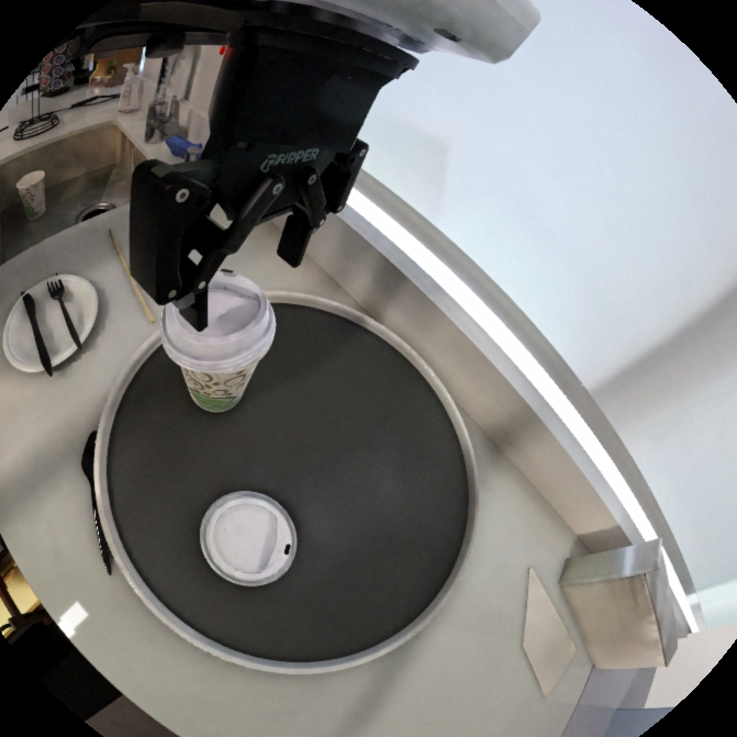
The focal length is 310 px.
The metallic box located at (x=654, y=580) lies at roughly 0.261 metres from the camera.
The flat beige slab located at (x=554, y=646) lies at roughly 0.310 metres from the camera.
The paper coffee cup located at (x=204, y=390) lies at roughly 0.239 metres from the camera.
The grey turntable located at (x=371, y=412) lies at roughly 0.378 metres from the camera.
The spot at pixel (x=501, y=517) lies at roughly 0.410 metres from the camera.
